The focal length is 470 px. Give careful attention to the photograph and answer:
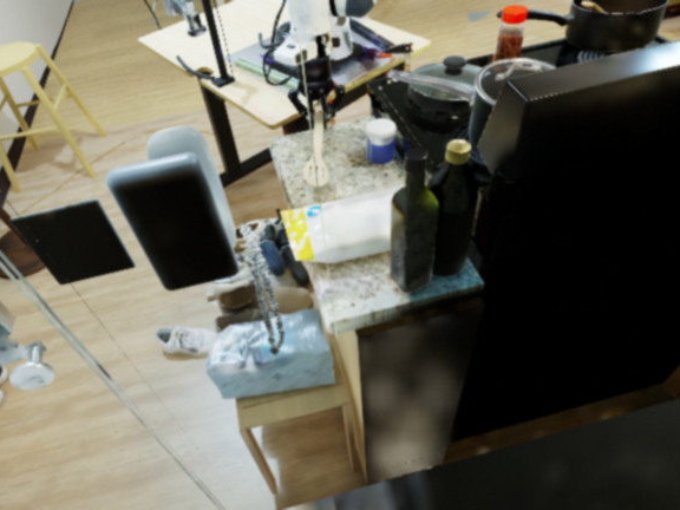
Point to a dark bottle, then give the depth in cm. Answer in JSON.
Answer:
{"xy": [411, 221], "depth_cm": 71.0}

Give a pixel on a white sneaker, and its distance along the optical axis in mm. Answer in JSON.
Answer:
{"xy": [185, 341], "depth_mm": 1726}

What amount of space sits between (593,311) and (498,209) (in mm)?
515

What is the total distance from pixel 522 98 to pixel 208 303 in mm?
1577

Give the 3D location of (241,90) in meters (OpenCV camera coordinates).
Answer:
(-0.319, -0.530, 1.499)

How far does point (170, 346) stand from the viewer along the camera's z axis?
5.656 feet

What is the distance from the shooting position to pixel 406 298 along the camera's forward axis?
0.834 m

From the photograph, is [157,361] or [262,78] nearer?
[262,78]

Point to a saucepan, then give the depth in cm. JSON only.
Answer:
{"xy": [483, 105], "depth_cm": 92.2}

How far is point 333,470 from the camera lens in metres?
1.460

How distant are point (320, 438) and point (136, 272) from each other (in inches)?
44.86

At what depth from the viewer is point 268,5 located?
1968mm

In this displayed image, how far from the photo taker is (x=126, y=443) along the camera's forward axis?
154.5 cm

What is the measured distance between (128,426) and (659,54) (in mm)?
1711

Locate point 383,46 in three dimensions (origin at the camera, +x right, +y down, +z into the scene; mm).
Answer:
(140, -693, 1583)

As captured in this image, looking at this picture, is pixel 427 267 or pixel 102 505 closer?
pixel 427 267

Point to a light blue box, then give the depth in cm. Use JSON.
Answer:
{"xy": [248, 373], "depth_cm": 106.8}

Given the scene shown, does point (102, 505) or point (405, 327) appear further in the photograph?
point (102, 505)

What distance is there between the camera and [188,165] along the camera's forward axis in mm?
498

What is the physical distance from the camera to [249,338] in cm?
108.7

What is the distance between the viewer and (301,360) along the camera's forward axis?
3.487 feet
